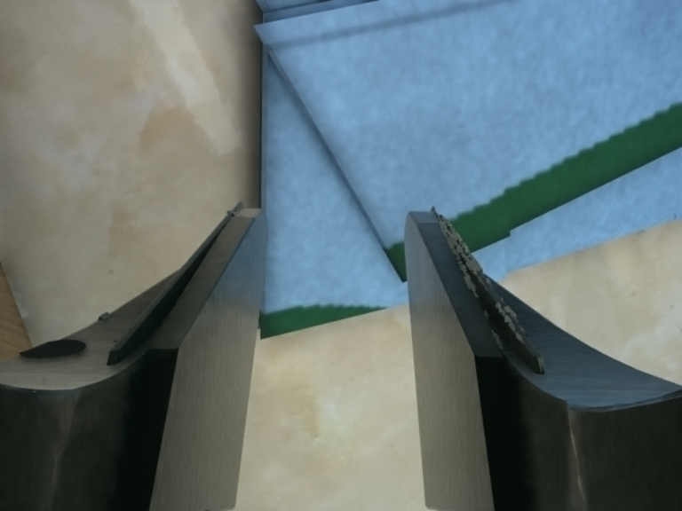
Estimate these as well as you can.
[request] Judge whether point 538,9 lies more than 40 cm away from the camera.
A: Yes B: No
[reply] B
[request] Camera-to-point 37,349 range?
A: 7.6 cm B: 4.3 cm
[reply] A
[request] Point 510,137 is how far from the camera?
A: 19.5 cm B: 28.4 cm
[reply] A
